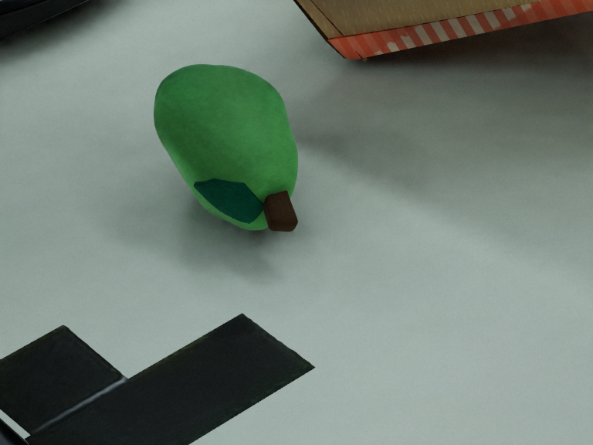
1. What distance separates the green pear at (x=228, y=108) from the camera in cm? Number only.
68.9
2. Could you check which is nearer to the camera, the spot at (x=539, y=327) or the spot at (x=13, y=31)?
spot at (x=539, y=327)
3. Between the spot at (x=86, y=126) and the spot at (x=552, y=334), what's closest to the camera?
spot at (x=552, y=334)
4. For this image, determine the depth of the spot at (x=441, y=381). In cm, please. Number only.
61.3
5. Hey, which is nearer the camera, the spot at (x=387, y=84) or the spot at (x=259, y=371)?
spot at (x=259, y=371)
